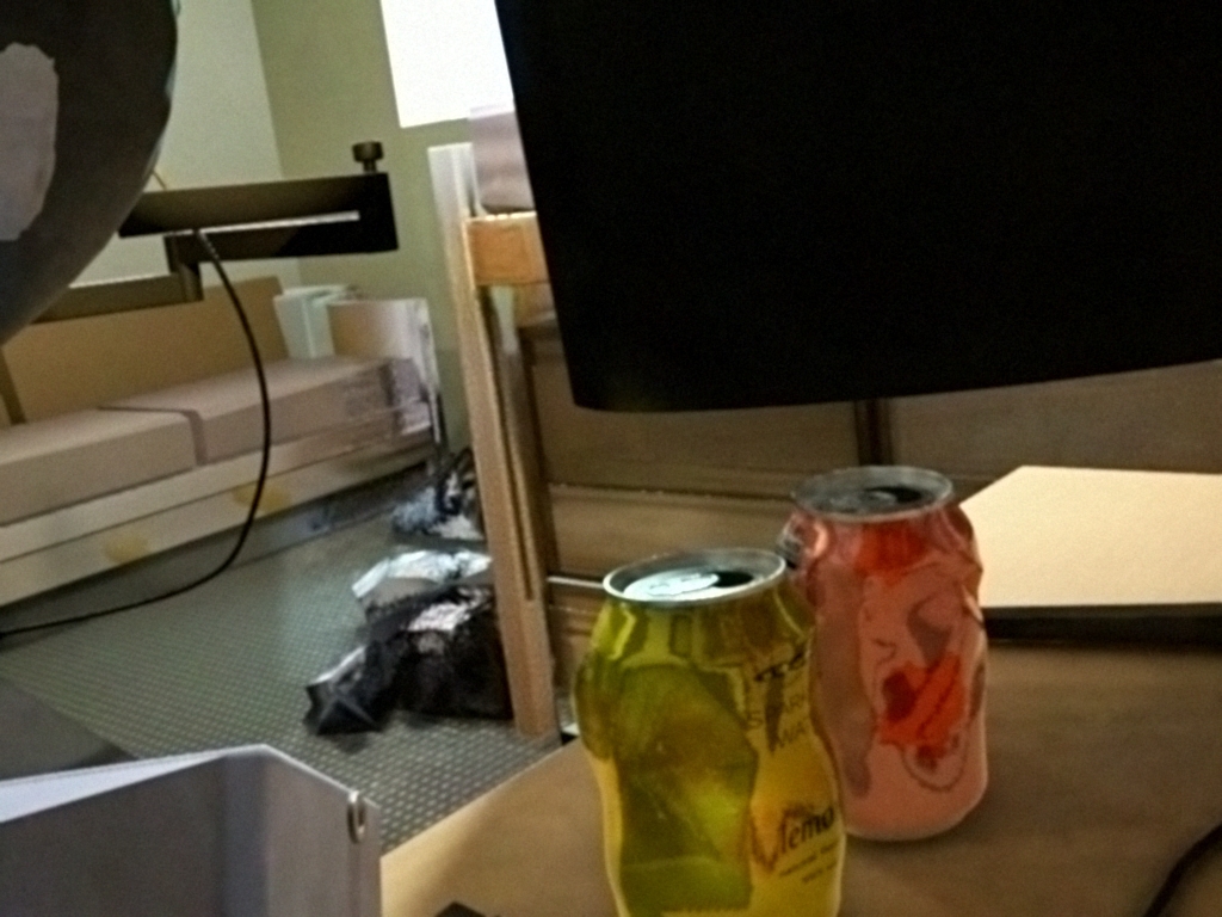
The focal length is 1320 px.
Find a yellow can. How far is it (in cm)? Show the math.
Location: (685, 674)
Endpoints: (589, 760), (825, 723)
Size in the image = sqrt((825 - 589)^2 + (760 - 723)^2) = 239 px
Physical size ≈ 7.1 cm
Depth = focal length * physical size / size in the image = 1320 * 7.1 / 239 = 39.2 cm
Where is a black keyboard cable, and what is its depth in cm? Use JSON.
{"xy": [1162, 893], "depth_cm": 39.7}
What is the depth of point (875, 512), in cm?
43.9
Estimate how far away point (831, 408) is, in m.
1.911
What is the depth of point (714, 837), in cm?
37.6
